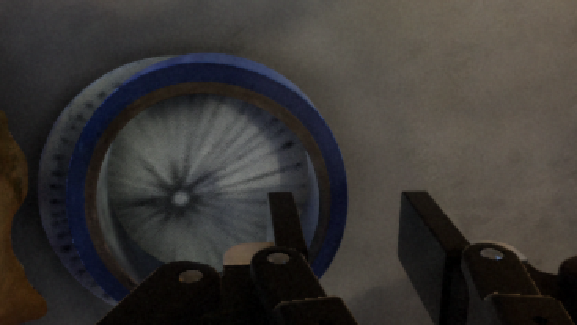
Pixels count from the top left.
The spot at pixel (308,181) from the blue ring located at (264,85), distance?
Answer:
about 4.9 centimeters
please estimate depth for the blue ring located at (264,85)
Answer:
about 18.2 centimeters
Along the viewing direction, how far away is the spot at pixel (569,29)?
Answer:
about 22.0 centimeters
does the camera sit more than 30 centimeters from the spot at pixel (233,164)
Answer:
no
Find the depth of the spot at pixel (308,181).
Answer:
about 21.7 centimeters
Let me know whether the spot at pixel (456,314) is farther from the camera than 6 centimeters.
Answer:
yes
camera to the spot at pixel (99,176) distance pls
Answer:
about 18.9 centimeters
